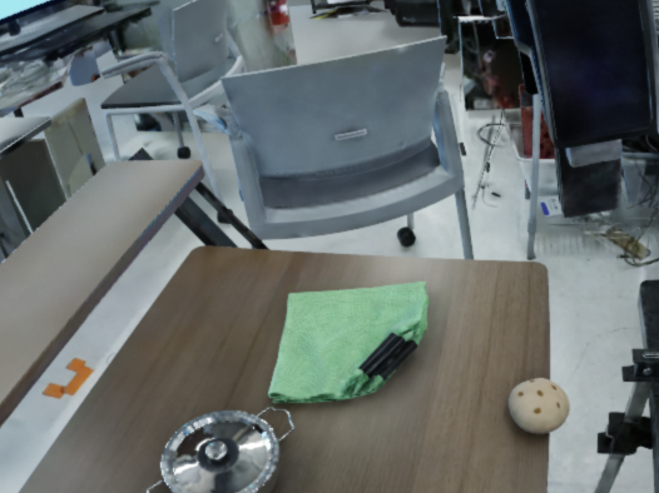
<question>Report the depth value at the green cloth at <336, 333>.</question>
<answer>609 millimetres</answer>
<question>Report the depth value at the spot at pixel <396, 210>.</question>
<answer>1305 millimetres</answer>
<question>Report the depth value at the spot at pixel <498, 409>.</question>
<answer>515 millimetres</answer>
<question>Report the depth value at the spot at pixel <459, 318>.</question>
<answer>619 millimetres</answer>
